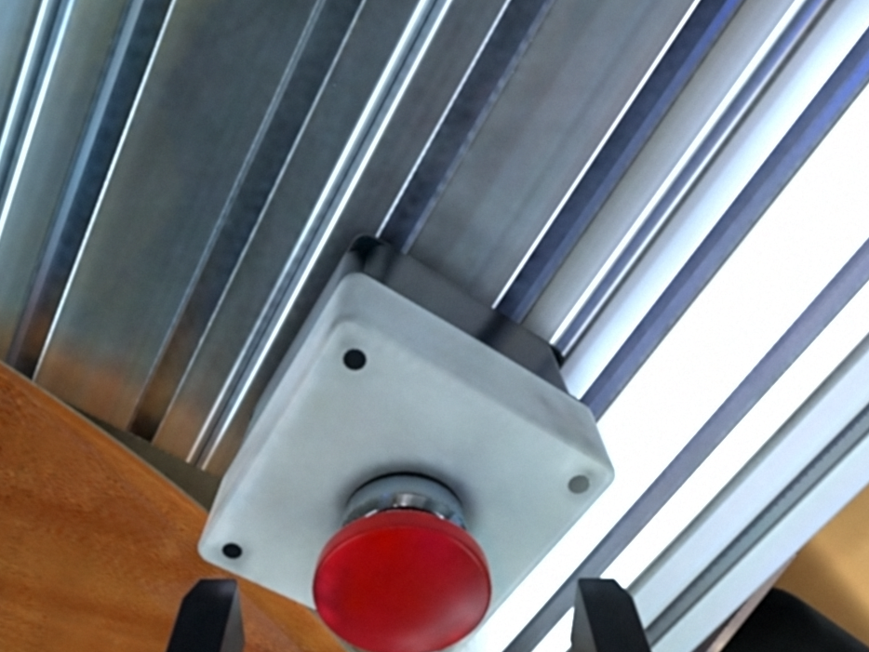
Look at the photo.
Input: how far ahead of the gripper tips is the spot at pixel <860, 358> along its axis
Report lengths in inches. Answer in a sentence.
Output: To be level with the spot at pixel <860, 358>, the gripper must still advance 3.9 inches.
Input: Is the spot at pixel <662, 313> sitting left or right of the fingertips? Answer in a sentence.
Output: In the photo, the spot at pixel <662, 313> is found to the right of the gripper.
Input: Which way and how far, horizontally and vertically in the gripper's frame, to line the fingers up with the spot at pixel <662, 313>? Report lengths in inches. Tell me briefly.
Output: Shift 3.1 inches right and 0.8 inches up.
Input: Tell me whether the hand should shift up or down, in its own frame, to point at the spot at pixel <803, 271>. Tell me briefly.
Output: It's up.
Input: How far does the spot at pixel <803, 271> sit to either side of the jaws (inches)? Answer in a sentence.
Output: Laterally, the spot at pixel <803, 271> lies away from the gripper tips by 4.5 inches right.
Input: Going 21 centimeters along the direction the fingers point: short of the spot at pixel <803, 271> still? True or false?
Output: false
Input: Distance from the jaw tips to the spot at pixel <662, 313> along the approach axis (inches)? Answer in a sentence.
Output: In the pointing direction, the distance still to close between the jaws and the spot at pixel <662, 313> is 4.3 inches.
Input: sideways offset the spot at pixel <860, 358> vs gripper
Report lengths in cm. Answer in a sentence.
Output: I need to move sideways to line up with the spot at pixel <860, 358>, and the move is 13.9 centimeters right.
